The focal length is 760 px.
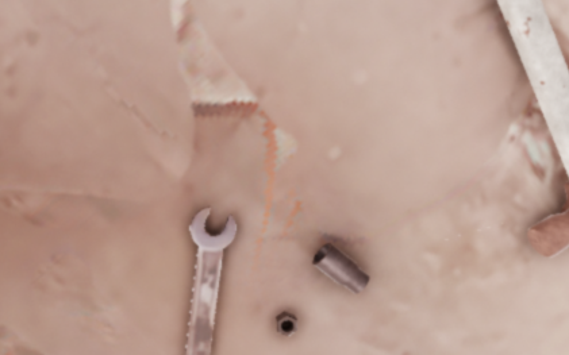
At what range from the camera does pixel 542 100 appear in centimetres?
57.3

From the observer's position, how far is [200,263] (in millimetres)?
549

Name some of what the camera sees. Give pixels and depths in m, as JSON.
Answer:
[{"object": "silver open-end wrench", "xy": [199, 331], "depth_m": 0.557}, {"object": "steel socket", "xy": [339, 269], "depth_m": 0.552}]

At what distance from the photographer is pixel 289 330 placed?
1.857ft

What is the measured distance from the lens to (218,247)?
54.9cm

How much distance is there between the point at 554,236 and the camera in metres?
0.57

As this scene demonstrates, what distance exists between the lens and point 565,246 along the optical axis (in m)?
0.58

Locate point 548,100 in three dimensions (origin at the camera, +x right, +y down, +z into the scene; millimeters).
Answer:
(177, -51, 568)

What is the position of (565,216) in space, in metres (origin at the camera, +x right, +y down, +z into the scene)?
(0.195, 0.030, 0.582)

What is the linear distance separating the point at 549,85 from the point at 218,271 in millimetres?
261

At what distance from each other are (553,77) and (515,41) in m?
0.04

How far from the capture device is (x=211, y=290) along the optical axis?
55.4 centimetres

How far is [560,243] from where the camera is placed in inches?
22.54
